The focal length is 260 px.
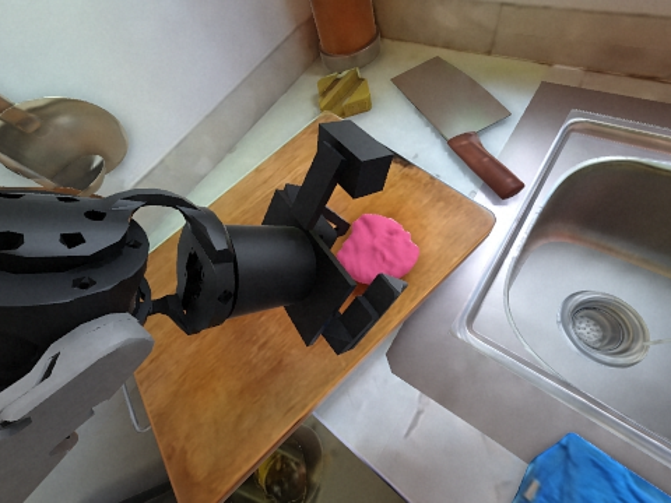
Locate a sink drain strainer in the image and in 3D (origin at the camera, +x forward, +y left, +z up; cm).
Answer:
[600,333], at (41.4, -44.3, -13.6)

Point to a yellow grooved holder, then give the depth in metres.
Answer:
(347, 92), 0.466 metres

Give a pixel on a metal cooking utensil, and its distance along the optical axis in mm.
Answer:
(58,120), 295 mm

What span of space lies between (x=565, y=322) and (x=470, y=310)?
253 millimetres

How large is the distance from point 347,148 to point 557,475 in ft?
0.98

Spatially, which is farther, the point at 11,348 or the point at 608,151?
the point at 608,151

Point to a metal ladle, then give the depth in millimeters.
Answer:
(78, 172), 332 millimeters

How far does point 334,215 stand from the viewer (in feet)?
0.86

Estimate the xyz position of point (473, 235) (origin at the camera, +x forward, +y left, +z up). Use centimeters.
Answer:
(27.6, -15.0, 1.7)

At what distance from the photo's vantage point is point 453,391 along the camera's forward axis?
248 millimetres

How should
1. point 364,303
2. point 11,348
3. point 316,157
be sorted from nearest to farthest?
point 11,348
point 316,157
point 364,303

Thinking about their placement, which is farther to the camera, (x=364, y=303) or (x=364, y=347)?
(x=364, y=347)

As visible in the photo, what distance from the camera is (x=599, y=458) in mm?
199

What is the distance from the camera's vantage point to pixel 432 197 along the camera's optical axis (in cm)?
30.9

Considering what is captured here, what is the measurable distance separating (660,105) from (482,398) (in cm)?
42.5

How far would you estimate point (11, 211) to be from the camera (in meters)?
0.09

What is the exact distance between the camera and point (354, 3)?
412 mm

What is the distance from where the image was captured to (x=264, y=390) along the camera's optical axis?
0.887ft

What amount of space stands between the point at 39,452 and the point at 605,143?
0.55 metres

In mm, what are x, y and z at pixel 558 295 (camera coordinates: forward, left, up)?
(410, -367, -72)

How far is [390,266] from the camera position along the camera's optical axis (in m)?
0.26

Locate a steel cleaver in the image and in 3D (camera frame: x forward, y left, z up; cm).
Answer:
[459, 120], at (37.1, -18.1, 18.8)
